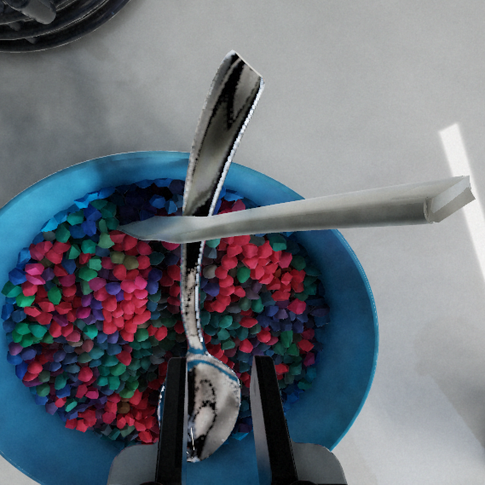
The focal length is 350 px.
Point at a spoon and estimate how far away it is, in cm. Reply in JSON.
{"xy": [236, 85], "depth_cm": 9.8}
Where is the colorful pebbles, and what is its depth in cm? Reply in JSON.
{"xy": [36, 340], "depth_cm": 16.3}
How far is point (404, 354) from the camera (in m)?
0.224
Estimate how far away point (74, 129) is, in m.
0.175
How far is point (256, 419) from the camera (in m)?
0.109
